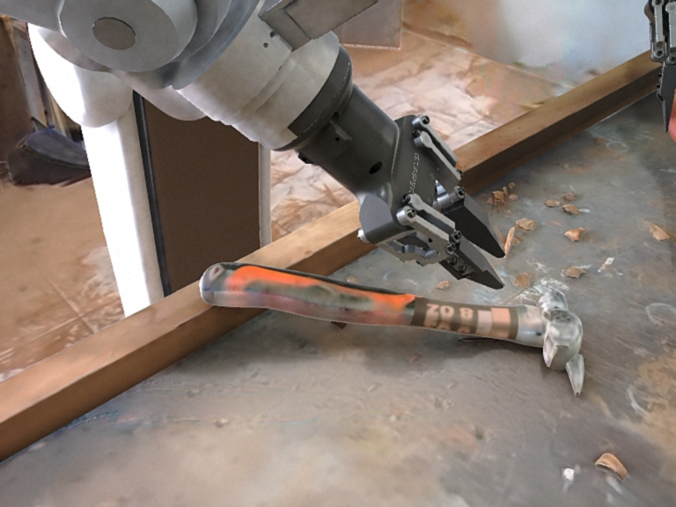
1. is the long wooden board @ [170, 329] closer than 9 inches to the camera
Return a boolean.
False
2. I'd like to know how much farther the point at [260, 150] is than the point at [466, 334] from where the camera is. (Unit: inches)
Approx. 16 inches.
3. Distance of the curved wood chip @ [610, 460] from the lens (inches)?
Approx. 18 inches.
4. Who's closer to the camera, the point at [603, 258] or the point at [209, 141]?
The point at [603, 258].
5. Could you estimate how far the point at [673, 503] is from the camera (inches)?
Approx. 17 inches.
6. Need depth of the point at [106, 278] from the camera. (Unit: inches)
Approx. 75 inches.
